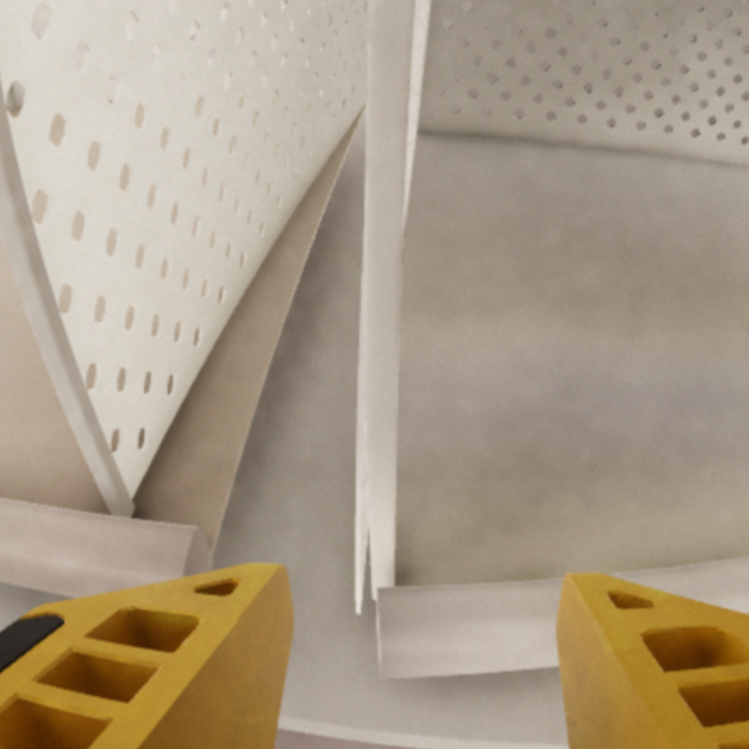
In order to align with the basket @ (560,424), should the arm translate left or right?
In the photo, the basket @ (560,424) is found to the right of the gripper.

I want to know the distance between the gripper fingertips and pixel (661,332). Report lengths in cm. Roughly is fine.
Pixel (661,332) lies roughly 25 centimeters from the fingertips.

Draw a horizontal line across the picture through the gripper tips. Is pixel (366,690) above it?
No.

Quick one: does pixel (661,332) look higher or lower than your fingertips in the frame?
Pixel (661,332) is higher in the frame.

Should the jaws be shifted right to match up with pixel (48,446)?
no

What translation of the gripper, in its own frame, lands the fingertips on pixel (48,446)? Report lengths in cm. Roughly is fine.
The TCP reaches pixel (48,446) after a tool-frame translation of 14 centimeters to the left, 4 centimeters down and 10 centimeters forward.

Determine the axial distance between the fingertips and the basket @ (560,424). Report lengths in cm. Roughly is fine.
Looking down the gripper's axis, the fingertips are behind the basket @ (560,424) by 15 centimeters.

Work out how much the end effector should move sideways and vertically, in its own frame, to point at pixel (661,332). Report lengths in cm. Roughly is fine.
The in-plane displacement from the gripper axis to pixel (661,332) amounts to 11 centimeters to the right and 5 centimeters down.

